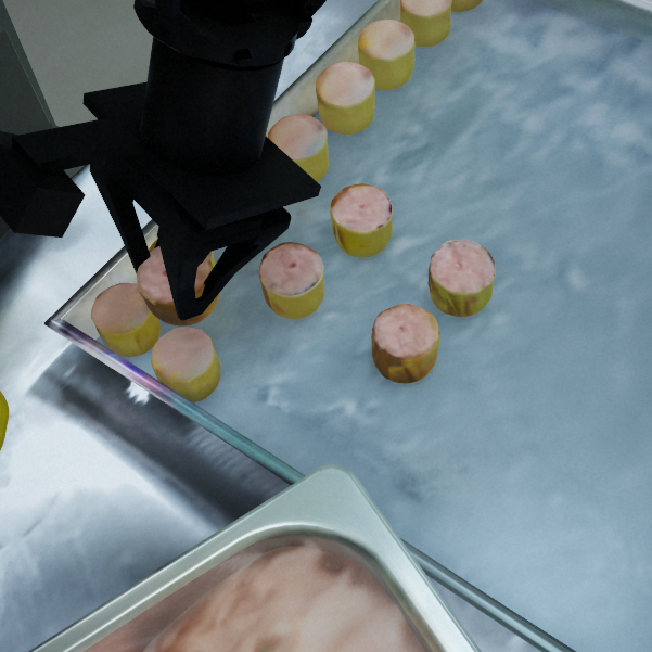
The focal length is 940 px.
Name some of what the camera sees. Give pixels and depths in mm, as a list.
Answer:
- dumpling (430, 21): 650 mm

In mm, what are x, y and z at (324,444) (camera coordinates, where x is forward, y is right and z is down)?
(526, -1, 66)

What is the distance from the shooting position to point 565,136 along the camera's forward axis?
0.624 metres

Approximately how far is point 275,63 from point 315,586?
0.767ft

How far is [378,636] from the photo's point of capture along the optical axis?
0.417m

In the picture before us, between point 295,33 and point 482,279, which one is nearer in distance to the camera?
point 295,33

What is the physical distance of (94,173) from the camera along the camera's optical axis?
45.1 cm

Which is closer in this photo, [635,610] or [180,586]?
[180,586]

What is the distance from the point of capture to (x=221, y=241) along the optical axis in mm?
433

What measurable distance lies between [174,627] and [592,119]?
42.2 cm

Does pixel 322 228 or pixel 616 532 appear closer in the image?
pixel 616 532

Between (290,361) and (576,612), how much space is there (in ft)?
0.684

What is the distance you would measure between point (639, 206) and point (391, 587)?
0.309 m

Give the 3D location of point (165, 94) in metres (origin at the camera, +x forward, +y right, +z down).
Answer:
(0.398, -0.068, -0.099)

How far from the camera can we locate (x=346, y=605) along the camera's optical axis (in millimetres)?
426

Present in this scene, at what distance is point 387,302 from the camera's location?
0.569 m

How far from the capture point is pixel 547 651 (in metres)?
0.437

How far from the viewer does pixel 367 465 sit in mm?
517
